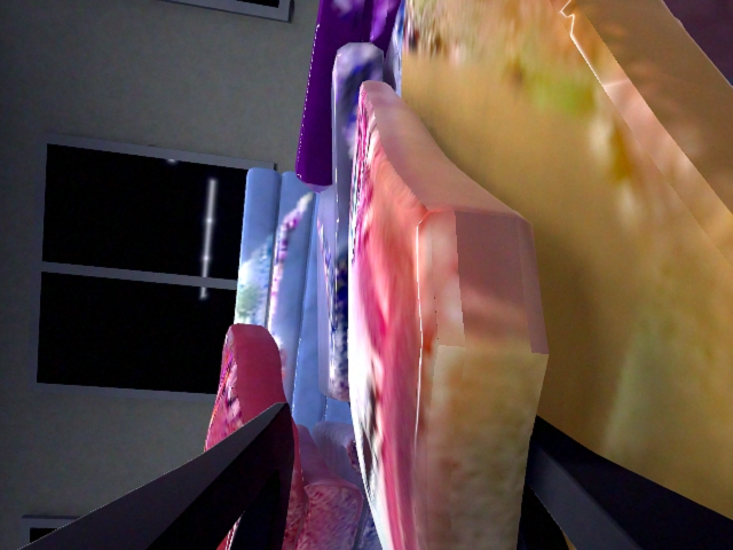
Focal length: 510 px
the point at (299, 335) vs the point at (712, 119), which is further away
a) the point at (299, 335)
b) the point at (712, 119)
a

What is the direct line distance between the light blue slab seen at (260, 194) and the point at (299, 335)?
a) 12.5 cm
b) 25.0 cm
b

From where this photo was taken, how far away is the light blue slab seen at (260, 194)?
a) 82.6 cm
b) 153.2 cm
a

Could you figure out which of the point at (415, 512) and the point at (496, 94) is farther away?
a) the point at (496, 94)
b) the point at (415, 512)
a

Nearer to camera: the point at (491, 243), or the point at (522, 203)?
a) the point at (522, 203)
b) the point at (491, 243)
b

Work out how far the point at (408, 454) is from the camera's viewpoint.
a) 5.7 cm
b) 15.8 cm
c) 9.5 cm
c

The point at (712, 119) from the point at (491, 243), distance?
a) 3.4 cm
b) 1.7 cm
a

